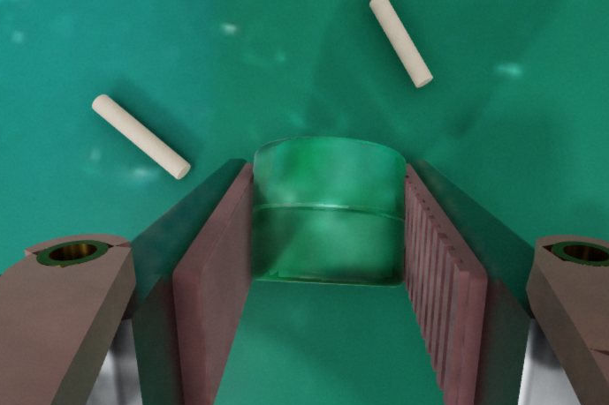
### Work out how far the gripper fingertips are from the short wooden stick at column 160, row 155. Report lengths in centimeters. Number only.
5.0

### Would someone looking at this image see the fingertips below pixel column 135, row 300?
no

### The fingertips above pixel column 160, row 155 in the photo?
no

